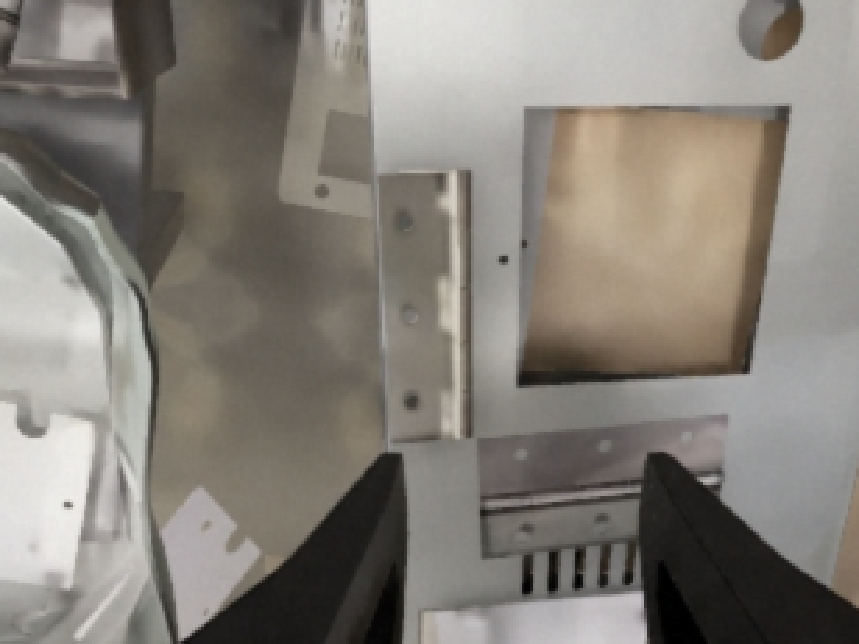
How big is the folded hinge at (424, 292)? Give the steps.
Actual size ≈ 7.0 cm
Edges: (423, 170), (427, 440)
Size in pixels = sqrt((427 - 423)^2 + (440 - 170)^2) = 270 px
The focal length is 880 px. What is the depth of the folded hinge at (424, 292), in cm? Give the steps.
Distance = focal length * actual size / size in pixels = 880 * 7.0 / 270 = 22.8 cm
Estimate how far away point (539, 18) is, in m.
0.195
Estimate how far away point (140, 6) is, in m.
0.315
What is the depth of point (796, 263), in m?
0.232
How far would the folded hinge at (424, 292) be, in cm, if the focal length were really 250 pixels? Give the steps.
Distance = focal length * actual size / size in pixels = 250 * 7.0 / 270 = 6.5 cm
